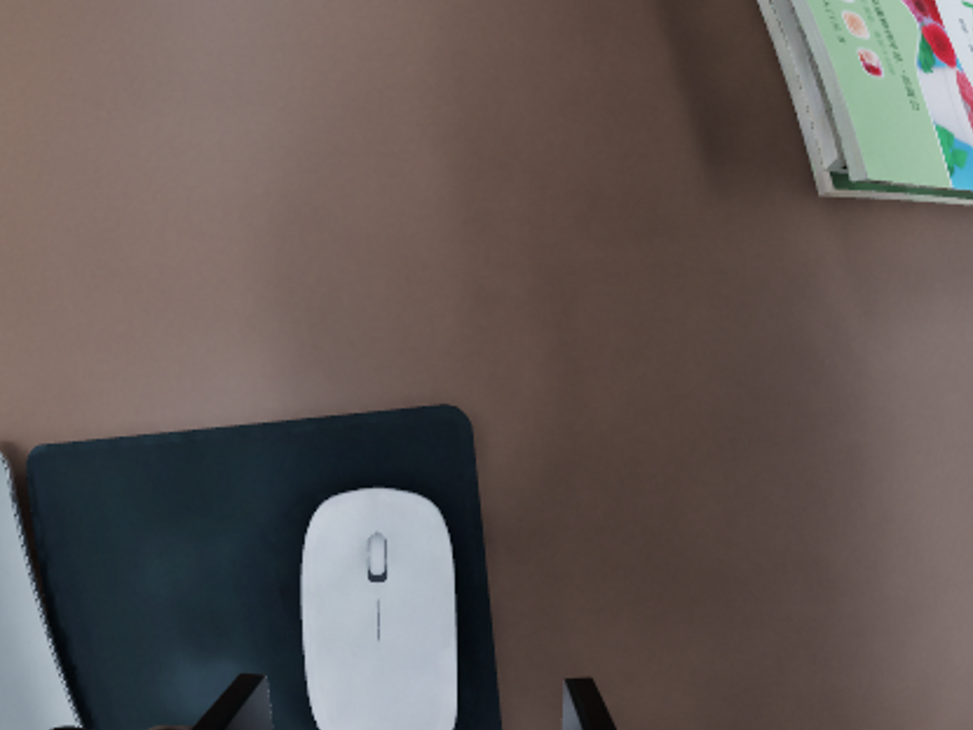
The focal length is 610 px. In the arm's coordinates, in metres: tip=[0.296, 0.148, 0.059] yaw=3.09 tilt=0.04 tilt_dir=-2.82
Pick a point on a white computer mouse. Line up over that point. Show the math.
White computer mouse: at (373, 541)
Where the gripper would land: (423, 626)
Offset right in the picture ≈ -0.017 m
Offset up in the picture ≈ 0.032 m
Picture right, in the arm's axes = (cos(yaw), sin(yaw)) = (cos(3.09), sin(3.09)) = (-0.999, 0.052)
Picture up, in the arm's axes = (-sin(yaw), cos(yaw)) = (-0.052, -0.999)
Move = offset right × picture right + offset up × picture up = -0.017 × (-0.999, 0.052) + 0.032 × (-0.052, -0.999) = (0.015, -0.033) m
Goal = tip + move = (0.296, 0.148) + (0.015, -0.033) = (0.311, 0.115) m
Length of the move = √(0.015² + (-0.033)²) = 0.036 m
Lined up before moving (within 0.02 m)? 0.036 ≥ 0.02, so no
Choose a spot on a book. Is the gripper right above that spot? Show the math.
Book: at (840, 186)
Where the gripper would land: (423, 626)
Offset right in the picture ≈ 0.193 m
Offset up in the picture ≈ 0.176 m
Picture right, in the arm's axes = (cos(yaw), sin(yaw)) = (cos(3.09), sin(3.09)) = (-0.999, 0.052)
Picture up, in the arm's axes = (-sin(yaw), cos(yaw)) = (-0.052, -0.999)
Move = offset right × picture right + offset up × picture up = 0.193 × (-0.999, 0.052) + 0.176 × (-0.052, -0.999) = (-0.202, -0.166) m
Goal = tip + move = (0.296, 0.148) + (-0.202, -0.166) = (0.094, -0.018) m
Length of the move = √((-0.202)² + (-0.166)²) = 0.261 m
Lined up (within 0.02 m)? 0.261 ≥ 0.02, so no
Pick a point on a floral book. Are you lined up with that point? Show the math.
Floral book: at (964, 15)
Where the gripper would land: (423, 626)
Offset right in the picture ≈ 0.296 m
Offset up in the picture ≈ 0.284 m
Picture right, in the arm's axes = (cos(yaw), sin(yaw)) = (cos(3.09), sin(3.09)) = (-0.999, 0.052)
Picture up, in the arm's axes = (-sin(yaw), cos(yaw)) = (-0.052, -0.999)
Move = offset right × picture right + offset up × picture up = 0.296 × (-0.999, 0.052) + 0.284 × (-0.052, -0.999) = (-0.310, -0.268) m
Goal = tip + move = (0.296, 0.148) + (-0.310, -0.268) = (-0.014, -0.120) m
Length of the move = √((-0.310)² + (-0.268)²) = 0.410 m
Lined up (within 0.02 m)? 0.410 ≥ 0.02, so no
